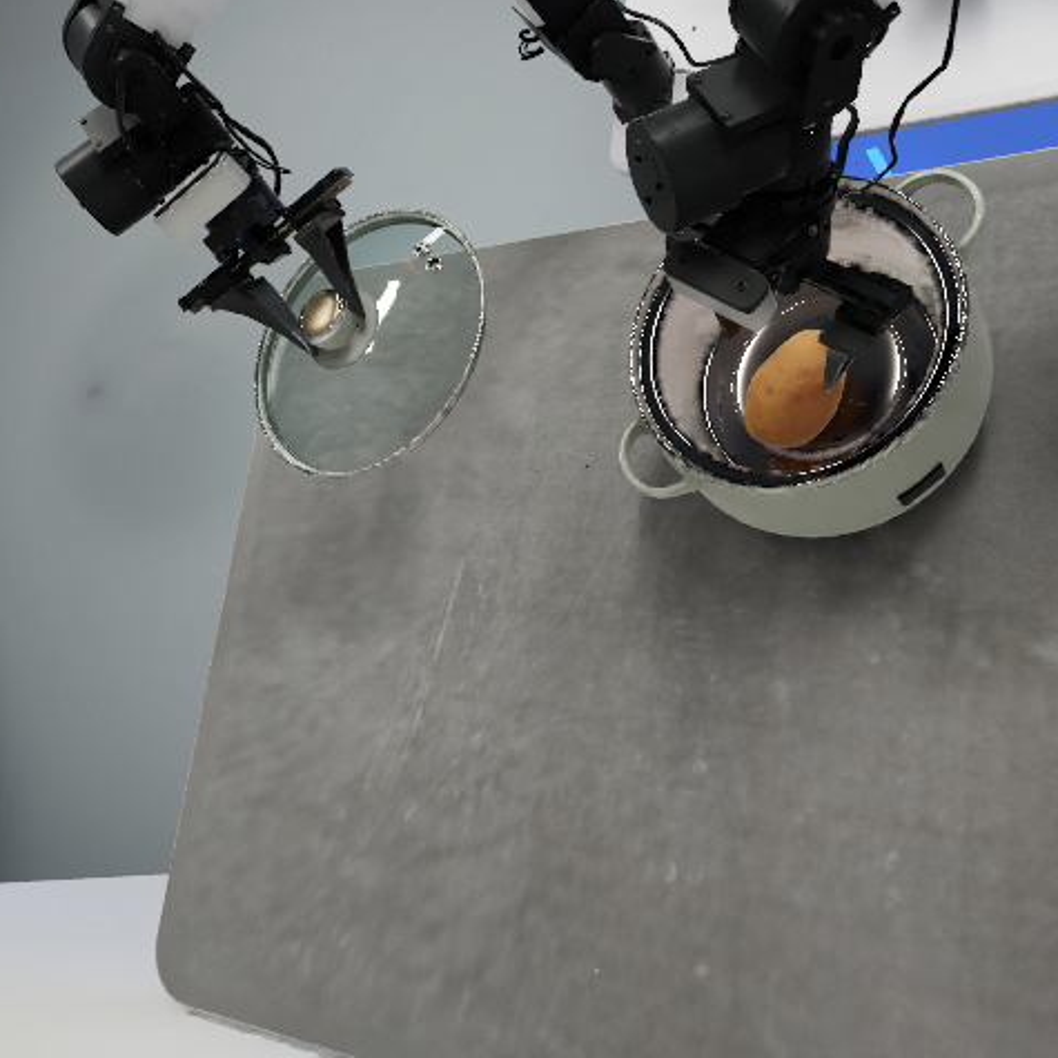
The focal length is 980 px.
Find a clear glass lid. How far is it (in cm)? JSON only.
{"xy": [410, 353], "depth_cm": 75.0}
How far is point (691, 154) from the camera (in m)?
0.512
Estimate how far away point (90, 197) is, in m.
0.692
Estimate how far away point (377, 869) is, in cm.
87.6
